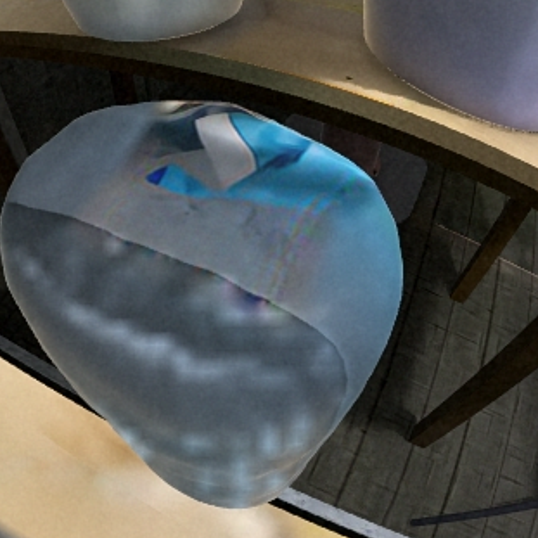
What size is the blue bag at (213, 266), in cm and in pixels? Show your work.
Physical size ≈ 24.9 cm
Edge pixels: (83, 397), (332, 148)
Apparent size = √((332 - 83)² + (397 - 148)²) = 352 px
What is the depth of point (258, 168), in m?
0.278
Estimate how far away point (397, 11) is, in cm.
25.2
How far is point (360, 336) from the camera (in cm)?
25.3
